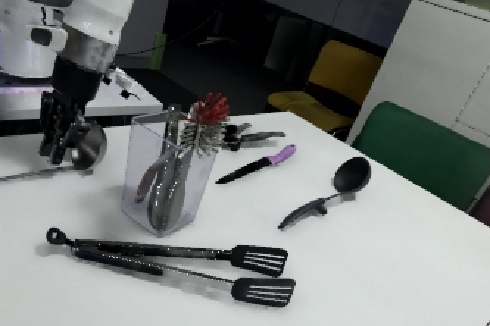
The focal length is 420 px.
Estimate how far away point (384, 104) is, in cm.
164.6
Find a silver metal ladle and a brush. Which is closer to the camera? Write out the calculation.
Silver metal ladle: pixel (80, 156), depth ≈ 78.6 cm
Brush: pixel (211, 118), depth ≈ 52.7 cm
Compare the depths: 52.7 < 78.6
Closer: brush
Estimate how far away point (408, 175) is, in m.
1.647
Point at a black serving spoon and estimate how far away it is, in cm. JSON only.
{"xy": [349, 179], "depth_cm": 96.8}
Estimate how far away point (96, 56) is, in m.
0.633
